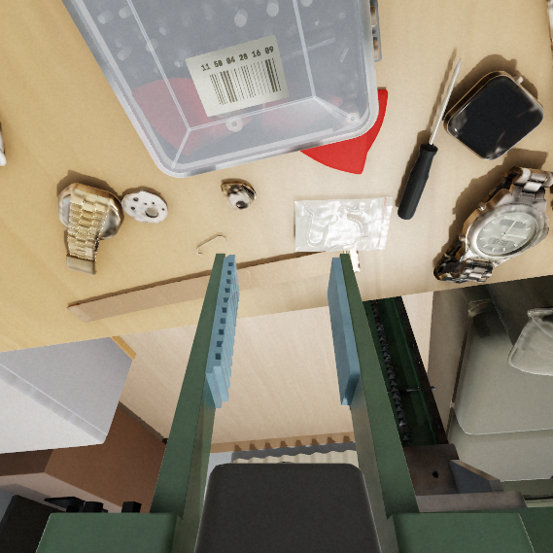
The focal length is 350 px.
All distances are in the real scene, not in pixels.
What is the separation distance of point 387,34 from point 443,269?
167 millimetres

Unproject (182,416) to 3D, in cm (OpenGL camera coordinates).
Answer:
(-2.4, -3.4, -9.9)

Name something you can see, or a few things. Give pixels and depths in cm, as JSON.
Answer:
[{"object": "small clear zip bag", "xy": [349, 224], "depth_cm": 21.9}, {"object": "silver digital watch", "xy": [497, 235], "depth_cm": 20.5}, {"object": "black handled small screwdriver", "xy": [412, 188], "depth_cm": 19.3}]

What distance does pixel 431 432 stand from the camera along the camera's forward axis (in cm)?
71.8

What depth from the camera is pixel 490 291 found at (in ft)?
3.742

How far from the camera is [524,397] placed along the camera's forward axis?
1.335 meters

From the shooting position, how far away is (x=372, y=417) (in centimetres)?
9.8

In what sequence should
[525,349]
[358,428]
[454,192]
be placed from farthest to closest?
[525,349], [454,192], [358,428]

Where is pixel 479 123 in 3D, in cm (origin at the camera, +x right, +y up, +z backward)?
(10.0, 7.7, -16.1)

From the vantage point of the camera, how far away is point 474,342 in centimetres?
117.4

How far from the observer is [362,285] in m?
0.274

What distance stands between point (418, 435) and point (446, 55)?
0.717 metres

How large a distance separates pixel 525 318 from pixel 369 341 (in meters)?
0.990

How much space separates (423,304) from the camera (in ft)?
5.580

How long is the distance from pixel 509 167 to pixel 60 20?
0.239 metres

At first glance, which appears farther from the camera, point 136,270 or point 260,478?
point 136,270

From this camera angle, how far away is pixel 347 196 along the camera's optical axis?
0.210 metres

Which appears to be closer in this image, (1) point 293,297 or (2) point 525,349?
(1) point 293,297
